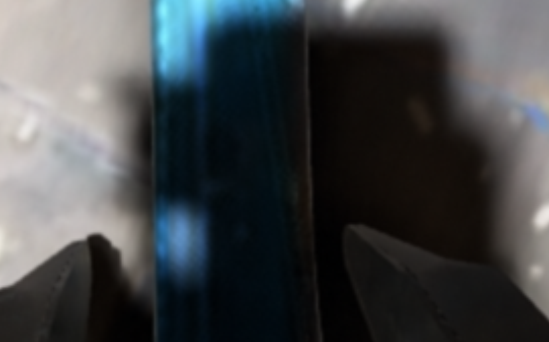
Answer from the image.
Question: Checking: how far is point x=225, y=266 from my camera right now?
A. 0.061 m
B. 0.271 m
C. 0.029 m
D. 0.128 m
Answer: D

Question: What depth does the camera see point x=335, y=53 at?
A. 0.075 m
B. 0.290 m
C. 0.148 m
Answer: C

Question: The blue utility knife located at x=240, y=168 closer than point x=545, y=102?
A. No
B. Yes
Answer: B

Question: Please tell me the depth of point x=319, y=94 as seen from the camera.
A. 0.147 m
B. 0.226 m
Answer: A

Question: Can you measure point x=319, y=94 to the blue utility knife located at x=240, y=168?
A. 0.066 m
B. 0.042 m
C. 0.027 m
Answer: C

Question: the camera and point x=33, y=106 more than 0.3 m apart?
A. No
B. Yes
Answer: A

